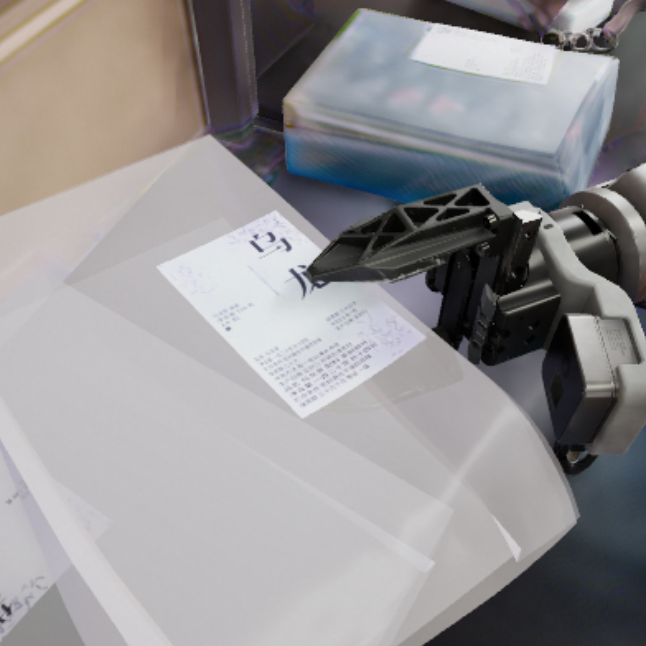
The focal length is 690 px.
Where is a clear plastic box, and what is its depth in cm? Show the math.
Location: (104, 317)
Endpoints: (28, 520), (431, 330)
Size in the image = sqrt((431 - 28)**2 + (520 - 330)**2) = 446 px
Physical size ~ 16.7 cm
Depth = focal length * physical size / size in the image = 690 * 16.7 / 446 = 25.8 cm
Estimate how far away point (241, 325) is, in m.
0.270
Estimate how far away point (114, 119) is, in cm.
45.2
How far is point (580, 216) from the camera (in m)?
0.326
